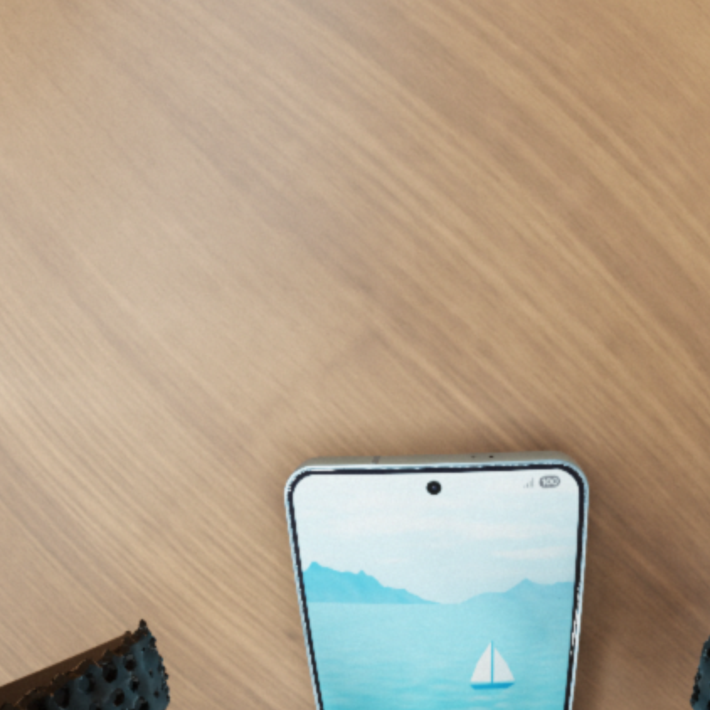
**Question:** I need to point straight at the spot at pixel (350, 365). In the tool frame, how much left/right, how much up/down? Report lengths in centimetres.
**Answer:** To line the gripper up with the spot at pixel (350, 365) in its own frame, it should move 1.9 centimetres left and 3.7 centimetres up.

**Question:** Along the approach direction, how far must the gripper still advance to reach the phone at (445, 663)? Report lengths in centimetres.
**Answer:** 4.5 centimetres ahead.

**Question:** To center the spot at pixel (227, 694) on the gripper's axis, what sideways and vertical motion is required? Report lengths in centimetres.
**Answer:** Aligning the claw with the spot at pixel (227, 694) in the tool frame takes 6.1 centimetres left and 6.3 centimetres down.

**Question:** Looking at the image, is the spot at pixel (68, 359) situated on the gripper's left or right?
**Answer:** Left, as far as I can tell.

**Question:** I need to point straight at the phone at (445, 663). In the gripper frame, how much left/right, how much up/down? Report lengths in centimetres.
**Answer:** Shift 0.4 centimetres right and 3.7 centimetres down.

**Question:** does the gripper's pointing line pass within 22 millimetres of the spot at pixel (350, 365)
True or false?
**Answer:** false

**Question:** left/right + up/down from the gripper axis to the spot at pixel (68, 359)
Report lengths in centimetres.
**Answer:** The gripper should go 9.6 centimetres left and 3.8 centimetres up.

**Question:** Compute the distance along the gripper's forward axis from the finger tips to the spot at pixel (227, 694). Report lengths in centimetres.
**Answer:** Roughly 5.1 centimetres.

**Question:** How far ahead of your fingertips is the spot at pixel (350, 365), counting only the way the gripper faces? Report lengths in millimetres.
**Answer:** Around 62 millimetres forward.

